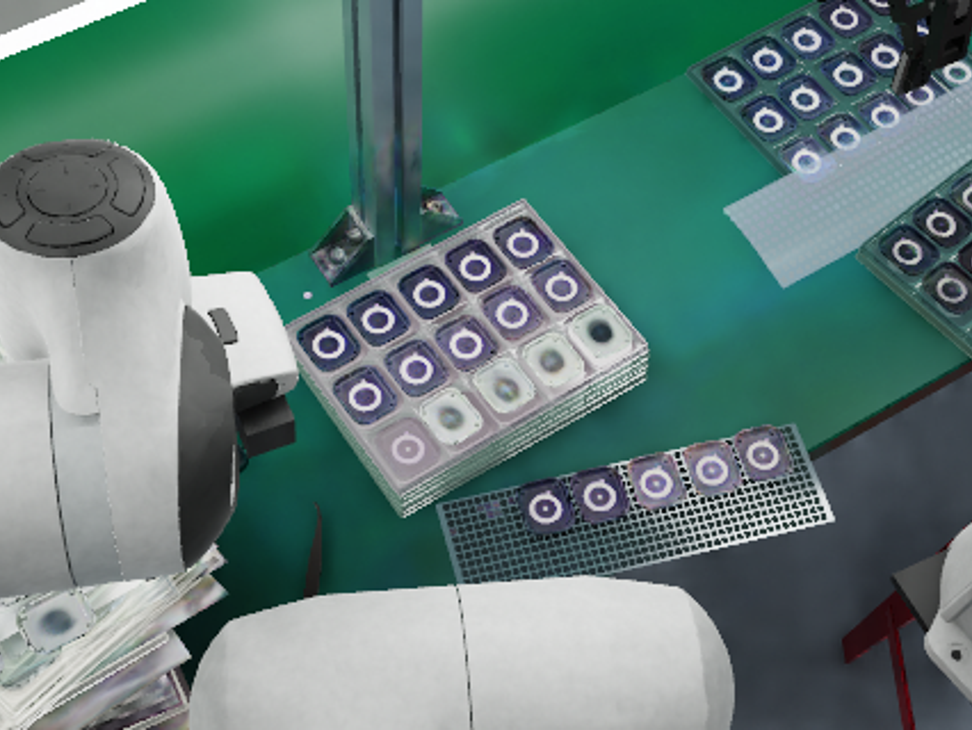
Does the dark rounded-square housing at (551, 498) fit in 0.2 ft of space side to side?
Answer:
Yes
